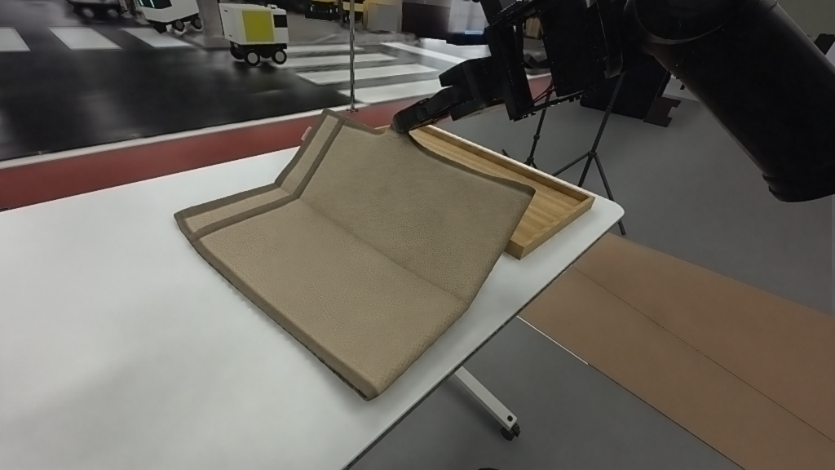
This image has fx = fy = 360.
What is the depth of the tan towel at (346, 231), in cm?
48.4
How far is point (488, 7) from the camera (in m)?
0.366
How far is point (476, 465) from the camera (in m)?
1.036
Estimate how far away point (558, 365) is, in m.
1.339
